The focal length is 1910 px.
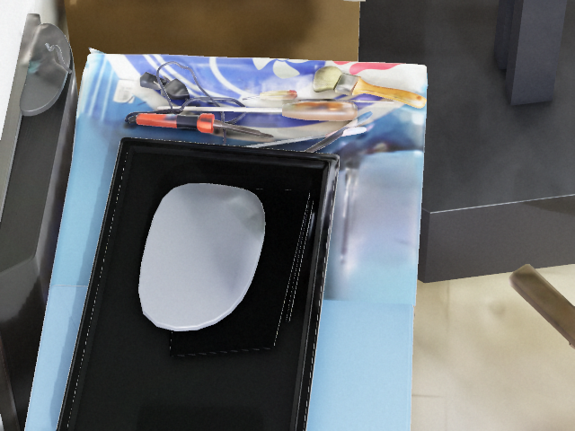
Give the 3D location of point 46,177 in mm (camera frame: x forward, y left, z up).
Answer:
(2908, 368, 58)

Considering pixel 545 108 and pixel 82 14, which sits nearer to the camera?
pixel 82 14

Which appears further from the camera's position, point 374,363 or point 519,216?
point 519,216

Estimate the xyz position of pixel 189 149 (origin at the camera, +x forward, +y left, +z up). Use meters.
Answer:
(2.886, 0.149, 0.100)

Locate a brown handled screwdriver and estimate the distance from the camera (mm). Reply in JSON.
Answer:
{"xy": [290, 110], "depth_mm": 2948}

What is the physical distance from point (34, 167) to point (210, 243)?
343 mm

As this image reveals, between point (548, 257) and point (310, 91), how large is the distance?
30.51 inches

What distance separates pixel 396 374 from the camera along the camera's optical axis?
266.5 cm

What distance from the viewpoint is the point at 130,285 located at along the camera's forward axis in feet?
8.958

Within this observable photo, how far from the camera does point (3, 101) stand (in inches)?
116.02

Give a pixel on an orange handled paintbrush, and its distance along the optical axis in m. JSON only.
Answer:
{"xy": [349, 85], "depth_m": 2.993}

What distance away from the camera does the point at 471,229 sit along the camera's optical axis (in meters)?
3.468

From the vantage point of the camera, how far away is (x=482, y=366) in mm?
3500

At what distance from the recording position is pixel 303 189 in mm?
2844

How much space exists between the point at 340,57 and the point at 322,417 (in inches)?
36.24

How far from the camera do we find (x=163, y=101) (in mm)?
2997

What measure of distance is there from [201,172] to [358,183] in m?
0.237

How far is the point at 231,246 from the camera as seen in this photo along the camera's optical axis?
2750 mm

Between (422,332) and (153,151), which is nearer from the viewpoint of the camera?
(153,151)

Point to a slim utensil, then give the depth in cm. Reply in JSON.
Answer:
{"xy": [331, 138], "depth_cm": 292.3}
